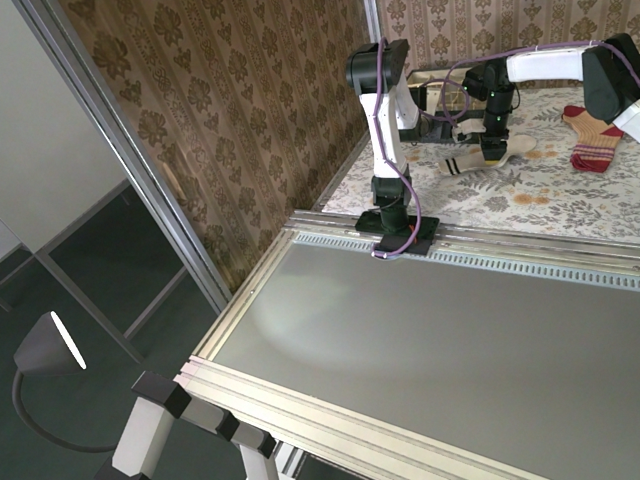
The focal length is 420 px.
The depth of the white sock located at (467, 162) is 116.4 cm.
From the lens, point (274, 147) is about 110.4 cm away.
The real-world distance between the white sock located at (467, 162) and point (274, 147) is approximately 53.2 cm.
Point (305, 124) is at a depth of 121.8 cm.
Point (61, 52) and point (572, 164) differ in depth, and the closer of them is point (61, 52).
Between point (497, 153) and point (264, 449), the one lying at greater depth is point (497, 153).
